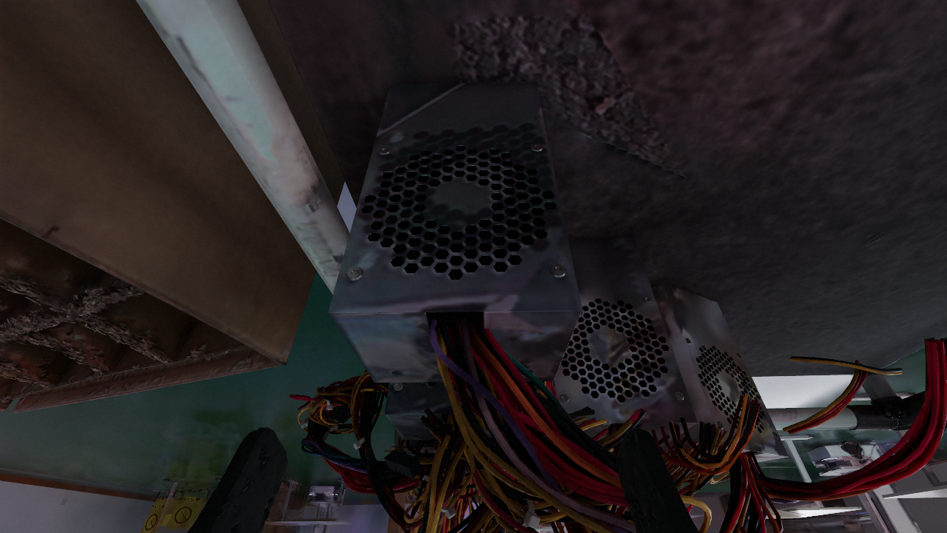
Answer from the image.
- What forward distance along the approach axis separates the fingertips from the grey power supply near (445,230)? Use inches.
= 2.2
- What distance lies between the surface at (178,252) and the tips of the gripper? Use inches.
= 7.9
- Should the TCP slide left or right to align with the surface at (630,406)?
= right
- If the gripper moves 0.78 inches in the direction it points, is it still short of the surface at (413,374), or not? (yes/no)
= Yes.
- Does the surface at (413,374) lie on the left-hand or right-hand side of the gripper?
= left
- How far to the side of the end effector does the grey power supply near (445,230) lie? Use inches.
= left by 0.2
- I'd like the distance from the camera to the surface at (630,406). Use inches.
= 9.2
